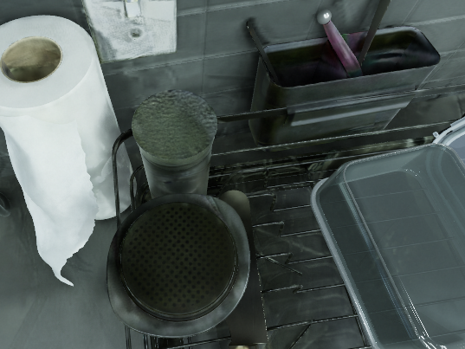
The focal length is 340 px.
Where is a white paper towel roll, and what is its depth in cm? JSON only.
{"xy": [59, 73], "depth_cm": 21.8}
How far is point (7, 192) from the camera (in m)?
0.41
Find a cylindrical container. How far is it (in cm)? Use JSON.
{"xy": [180, 145], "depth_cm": 21.9}
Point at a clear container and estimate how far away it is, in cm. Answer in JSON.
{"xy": [388, 257], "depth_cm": 26.5}
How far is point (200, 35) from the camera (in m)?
0.29
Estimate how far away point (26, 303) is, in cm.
35.7
